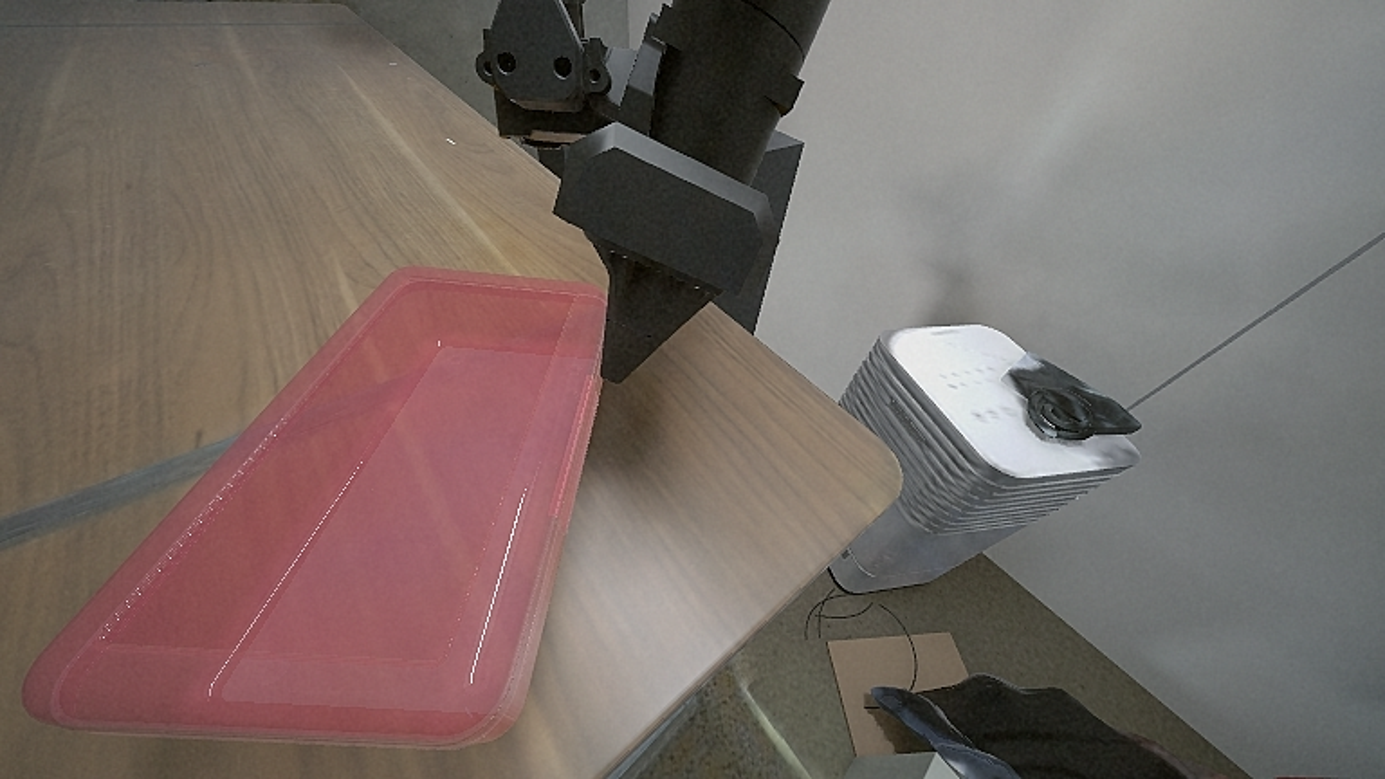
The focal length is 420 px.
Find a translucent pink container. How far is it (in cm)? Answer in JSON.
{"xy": [325, 552], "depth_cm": 13.1}
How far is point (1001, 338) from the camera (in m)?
0.798
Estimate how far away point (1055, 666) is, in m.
0.977
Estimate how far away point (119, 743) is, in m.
0.139
